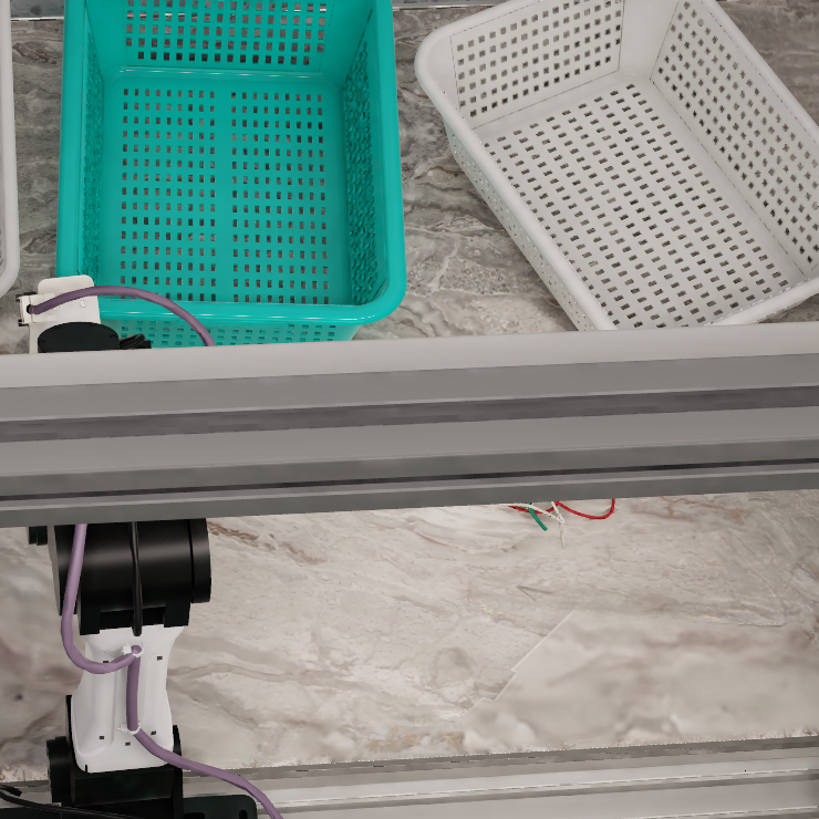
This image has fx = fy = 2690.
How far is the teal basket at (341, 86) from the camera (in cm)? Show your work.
True span ≈ 26.7 cm
Edge pixels: (58, 173), (401, 173)
Apparent span = 401 - 58 = 343 px
Depth = focal length * true span / apparent span = 2690 * 26.7 / 343 = 209.4 cm
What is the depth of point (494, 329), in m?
2.16
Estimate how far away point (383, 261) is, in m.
2.07
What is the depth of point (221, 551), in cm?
203.2
